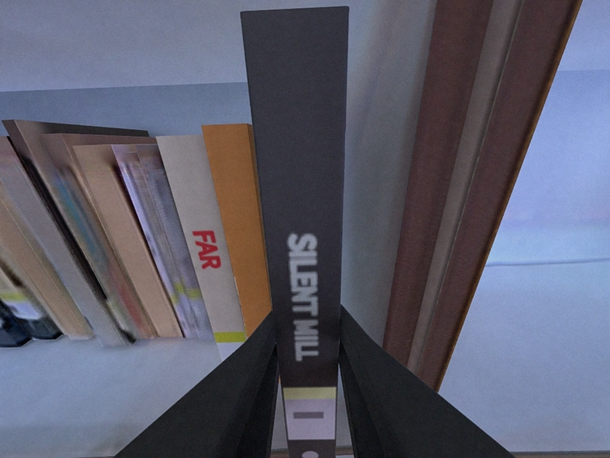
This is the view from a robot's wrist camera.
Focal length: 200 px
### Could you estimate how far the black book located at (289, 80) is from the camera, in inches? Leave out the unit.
2.1

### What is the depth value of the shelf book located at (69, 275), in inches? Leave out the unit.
7.4

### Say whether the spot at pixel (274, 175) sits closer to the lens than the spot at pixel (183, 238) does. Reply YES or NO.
YES.

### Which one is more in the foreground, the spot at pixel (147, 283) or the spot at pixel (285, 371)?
spot at pixel (285, 371)

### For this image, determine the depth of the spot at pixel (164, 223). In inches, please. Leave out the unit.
6.8

